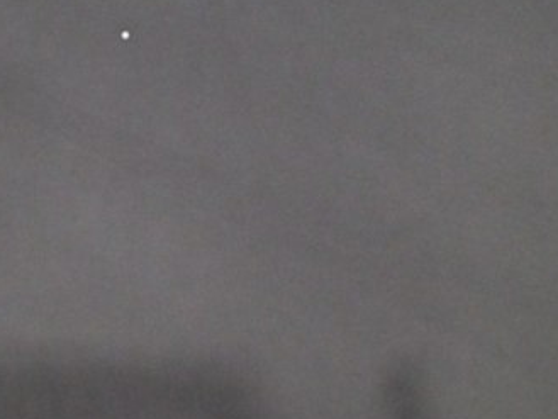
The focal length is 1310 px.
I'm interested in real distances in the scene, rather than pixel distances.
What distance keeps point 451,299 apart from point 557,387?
1.30 inches

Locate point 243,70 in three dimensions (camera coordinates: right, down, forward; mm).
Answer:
(-10, -38, 360)

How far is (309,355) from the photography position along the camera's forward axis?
0.323 meters

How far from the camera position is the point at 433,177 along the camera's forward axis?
1.149 feet

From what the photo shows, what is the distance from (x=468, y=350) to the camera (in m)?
0.328

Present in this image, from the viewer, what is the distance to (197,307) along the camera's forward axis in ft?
1.071

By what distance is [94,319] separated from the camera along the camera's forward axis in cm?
32.2

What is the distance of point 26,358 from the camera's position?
0.316 m

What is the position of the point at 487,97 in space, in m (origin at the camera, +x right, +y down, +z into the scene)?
(0.057, -0.031, 0.363)

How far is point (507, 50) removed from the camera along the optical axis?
1.219 feet

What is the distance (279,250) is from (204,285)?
0.071 ft

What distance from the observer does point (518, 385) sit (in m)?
0.325

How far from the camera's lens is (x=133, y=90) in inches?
13.95

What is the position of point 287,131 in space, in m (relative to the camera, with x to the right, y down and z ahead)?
(0.002, -0.021, 0.353)
